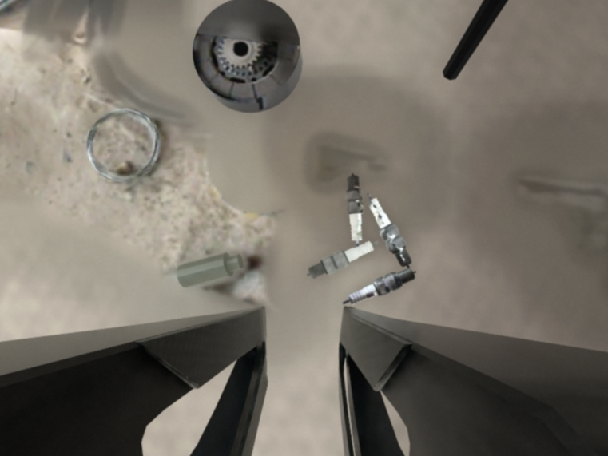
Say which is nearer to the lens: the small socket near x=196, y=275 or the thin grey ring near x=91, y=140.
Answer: Should be the small socket.
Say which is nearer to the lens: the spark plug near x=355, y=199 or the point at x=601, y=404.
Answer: Should be the point at x=601, y=404.
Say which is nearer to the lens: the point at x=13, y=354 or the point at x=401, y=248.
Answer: Should be the point at x=13, y=354.
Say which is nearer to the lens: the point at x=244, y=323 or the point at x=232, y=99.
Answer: Should be the point at x=244, y=323.
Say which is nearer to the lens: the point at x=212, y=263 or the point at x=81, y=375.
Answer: Should be the point at x=81, y=375.
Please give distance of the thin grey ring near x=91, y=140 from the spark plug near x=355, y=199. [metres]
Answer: It comes to 0.309 m.
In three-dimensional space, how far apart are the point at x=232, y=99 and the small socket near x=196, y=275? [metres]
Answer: roughly 0.187 m
